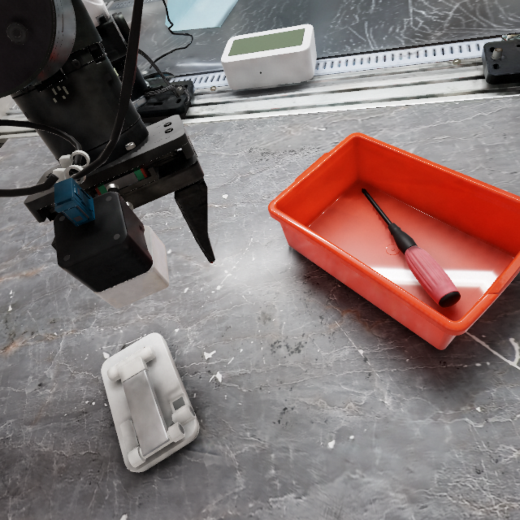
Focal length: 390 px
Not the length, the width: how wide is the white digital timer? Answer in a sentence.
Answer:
The estimated width of the white digital timer is 3.3 inches.
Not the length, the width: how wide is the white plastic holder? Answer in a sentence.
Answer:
The estimated width of the white plastic holder is 2.7 inches.
